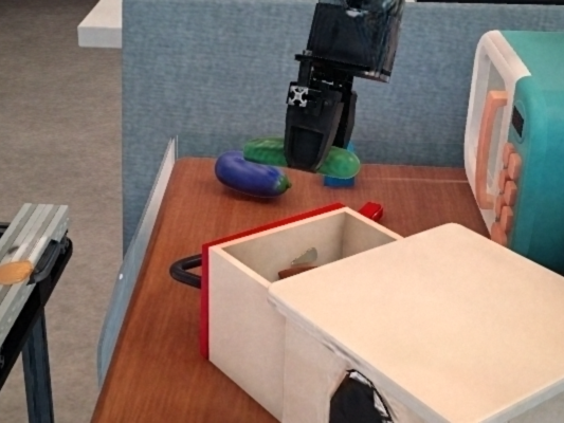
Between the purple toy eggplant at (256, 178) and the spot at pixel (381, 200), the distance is 118 millimeters.
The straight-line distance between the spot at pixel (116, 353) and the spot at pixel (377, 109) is 449 millimeters.
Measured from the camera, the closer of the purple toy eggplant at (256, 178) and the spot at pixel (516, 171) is the spot at pixel (516, 171).
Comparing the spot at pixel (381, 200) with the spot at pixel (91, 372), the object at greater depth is the spot at pixel (91, 372).
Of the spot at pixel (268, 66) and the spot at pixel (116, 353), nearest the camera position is the spot at pixel (116, 353).
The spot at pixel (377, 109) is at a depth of 983 millimeters.
